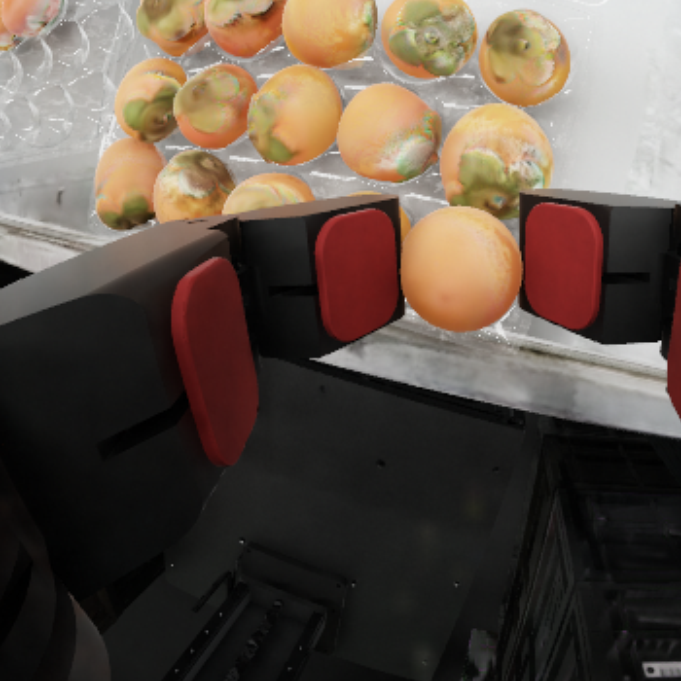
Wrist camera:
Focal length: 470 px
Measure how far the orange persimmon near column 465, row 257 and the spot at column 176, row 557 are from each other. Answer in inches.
33 inches
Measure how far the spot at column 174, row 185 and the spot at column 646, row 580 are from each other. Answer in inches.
21 inches
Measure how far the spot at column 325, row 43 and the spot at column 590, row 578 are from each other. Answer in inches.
20 inches
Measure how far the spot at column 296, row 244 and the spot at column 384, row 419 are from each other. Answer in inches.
19 inches
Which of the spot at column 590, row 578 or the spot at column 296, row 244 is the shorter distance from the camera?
the spot at column 296, row 244
